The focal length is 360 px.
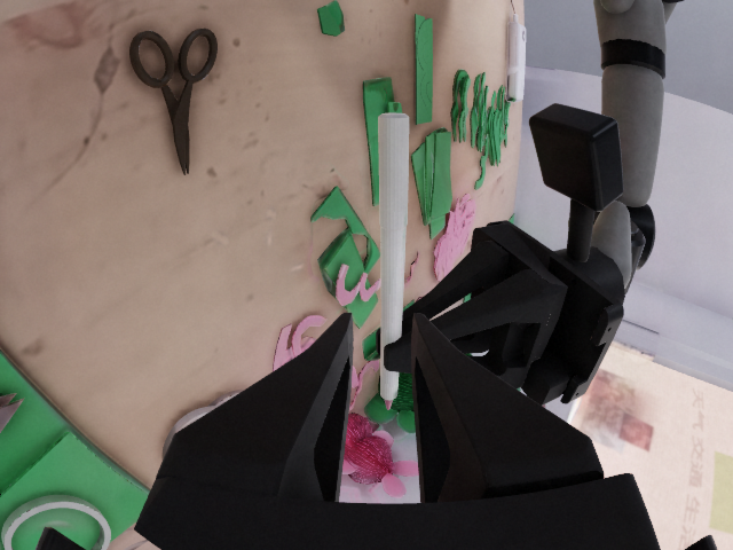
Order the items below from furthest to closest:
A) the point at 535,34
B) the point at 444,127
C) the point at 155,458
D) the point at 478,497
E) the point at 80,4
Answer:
the point at 535,34
the point at 444,127
the point at 155,458
the point at 80,4
the point at 478,497

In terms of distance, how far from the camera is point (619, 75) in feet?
0.711

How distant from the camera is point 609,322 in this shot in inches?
5.24

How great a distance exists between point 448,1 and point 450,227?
30.9 centimetres

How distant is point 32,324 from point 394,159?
0.193 meters

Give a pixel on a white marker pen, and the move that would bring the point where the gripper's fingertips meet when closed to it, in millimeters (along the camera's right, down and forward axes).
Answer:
(391, 261), offset (4, -23, 18)

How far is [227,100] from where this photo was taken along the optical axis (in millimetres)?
188

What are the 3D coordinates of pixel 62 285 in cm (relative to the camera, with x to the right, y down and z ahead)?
(-15.7, 0.6, 13.9)

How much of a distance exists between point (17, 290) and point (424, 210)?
1.322 feet

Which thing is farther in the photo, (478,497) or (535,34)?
(535,34)

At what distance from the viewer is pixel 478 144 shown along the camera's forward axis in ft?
1.660

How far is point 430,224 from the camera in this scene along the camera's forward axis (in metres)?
0.452

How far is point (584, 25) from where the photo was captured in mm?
879

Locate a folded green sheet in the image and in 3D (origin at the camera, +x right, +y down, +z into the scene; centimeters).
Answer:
(430,142), at (7.2, -15.0, 38.4)

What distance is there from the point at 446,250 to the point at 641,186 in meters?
0.302

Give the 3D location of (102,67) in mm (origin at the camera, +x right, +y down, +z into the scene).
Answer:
(-129, -101, 121)

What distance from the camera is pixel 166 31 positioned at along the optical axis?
14.0 cm

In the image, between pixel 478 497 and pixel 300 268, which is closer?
pixel 478 497

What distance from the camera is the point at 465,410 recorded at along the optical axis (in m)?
0.055
